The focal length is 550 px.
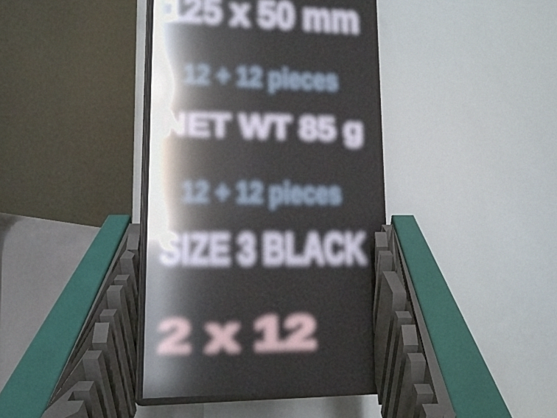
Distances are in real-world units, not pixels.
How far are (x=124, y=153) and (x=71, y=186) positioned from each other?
4.50 inches

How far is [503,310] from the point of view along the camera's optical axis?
0.165 meters

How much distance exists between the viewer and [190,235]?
9.6cm

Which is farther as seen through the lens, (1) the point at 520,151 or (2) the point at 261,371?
(1) the point at 520,151

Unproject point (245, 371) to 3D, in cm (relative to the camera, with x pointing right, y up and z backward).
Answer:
(-0.6, -2.8, -9.5)

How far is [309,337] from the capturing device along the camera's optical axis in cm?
9.8

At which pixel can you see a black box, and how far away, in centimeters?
[247, 84], 10.1 centimeters

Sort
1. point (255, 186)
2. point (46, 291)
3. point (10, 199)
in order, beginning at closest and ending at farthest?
point (255, 186) < point (46, 291) < point (10, 199)

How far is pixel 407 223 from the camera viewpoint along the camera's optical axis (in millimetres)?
99

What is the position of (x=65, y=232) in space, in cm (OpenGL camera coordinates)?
(-19.9, -2.2, -51.4)

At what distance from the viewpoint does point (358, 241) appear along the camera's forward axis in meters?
0.101

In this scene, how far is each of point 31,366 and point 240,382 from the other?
0.035 meters

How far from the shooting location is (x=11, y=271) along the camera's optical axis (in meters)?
0.431

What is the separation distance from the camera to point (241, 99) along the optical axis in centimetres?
10.1

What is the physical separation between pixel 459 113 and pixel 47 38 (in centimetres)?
107.0

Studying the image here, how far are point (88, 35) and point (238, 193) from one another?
1.094 meters

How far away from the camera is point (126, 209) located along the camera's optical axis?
1031mm

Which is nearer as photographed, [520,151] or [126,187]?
[520,151]
